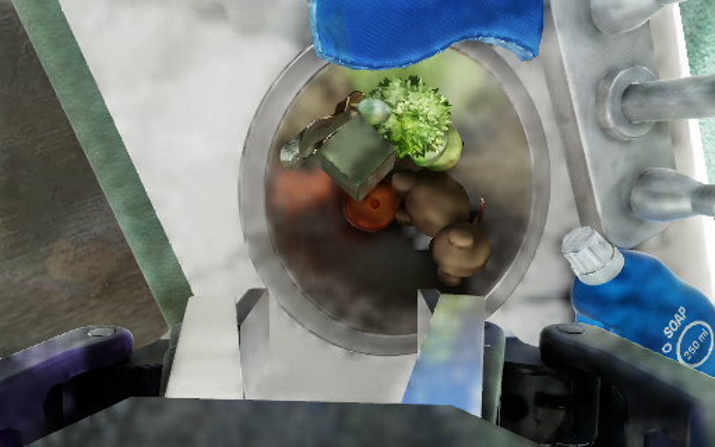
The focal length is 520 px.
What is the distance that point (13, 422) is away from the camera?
0.083 metres

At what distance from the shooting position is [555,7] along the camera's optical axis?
249 millimetres

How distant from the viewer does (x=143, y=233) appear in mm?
607

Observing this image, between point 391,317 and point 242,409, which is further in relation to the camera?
point 391,317

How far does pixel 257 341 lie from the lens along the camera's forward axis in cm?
14.0

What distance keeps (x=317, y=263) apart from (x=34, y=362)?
200 mm

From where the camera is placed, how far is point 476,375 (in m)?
0.070

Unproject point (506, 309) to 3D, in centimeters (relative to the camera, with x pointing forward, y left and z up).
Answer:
(28.3, -8.1, -4.7)

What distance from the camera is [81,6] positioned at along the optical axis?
197 mm

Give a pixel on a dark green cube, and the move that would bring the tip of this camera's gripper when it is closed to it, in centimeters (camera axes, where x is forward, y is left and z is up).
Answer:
[362, 159], offset (10.7, -0.7, 6.2)

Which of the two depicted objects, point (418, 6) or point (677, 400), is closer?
point (677, 400)

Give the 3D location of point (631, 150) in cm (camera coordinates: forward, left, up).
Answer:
(27.7, -14.6, 3.9)

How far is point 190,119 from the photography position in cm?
21.6

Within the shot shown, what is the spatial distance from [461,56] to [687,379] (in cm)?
20.2

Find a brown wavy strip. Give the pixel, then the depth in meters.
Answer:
(289, 154), 0.261 meters

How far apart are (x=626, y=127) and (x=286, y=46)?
0.567 feet

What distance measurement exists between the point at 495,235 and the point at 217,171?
16.0 cm

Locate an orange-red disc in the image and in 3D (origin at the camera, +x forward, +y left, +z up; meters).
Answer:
(356,213), at (0.296, 0.000, 0.006)

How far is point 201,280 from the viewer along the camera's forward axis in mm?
226

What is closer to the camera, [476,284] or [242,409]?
[242,409]
